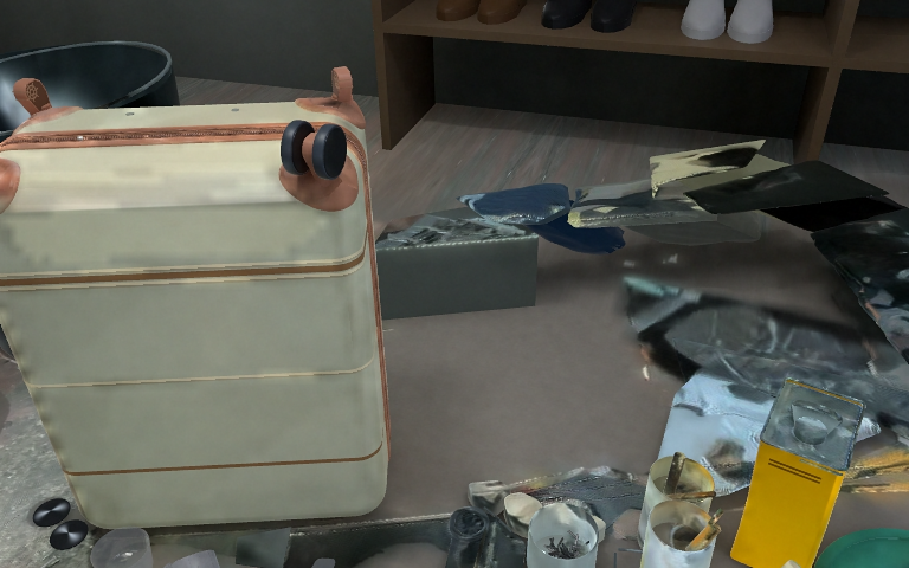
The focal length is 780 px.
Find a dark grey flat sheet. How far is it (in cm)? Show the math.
Position in the image: (266, 556)
Edge pixels: (236, 547), (287, 547)
Apparent span = 287 - 236 = 51 px
True span ≈ 6.5 cm
Depth = focal length × true span / apparent span = 780 × 6.5 / 51 = 99.4 cm
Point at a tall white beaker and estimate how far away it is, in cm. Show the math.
Position in the image: (676, 535)
Edge pixels: (646, 531), (714, 543)
Apparent span = √((714 - 646)² + (543 - 531)²) = 69 px
True span ≈ 7.1 cm
Depth = focal length × true span / apparent span = 780 × 7.1 / 69 = 80.3 cm
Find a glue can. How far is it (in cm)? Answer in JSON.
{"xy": [791, 458], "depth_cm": 84.8}
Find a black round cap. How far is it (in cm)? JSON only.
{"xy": [77, 530], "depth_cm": 101.8}
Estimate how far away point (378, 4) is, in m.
1.813
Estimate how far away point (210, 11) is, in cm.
236.5
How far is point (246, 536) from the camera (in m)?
1.009
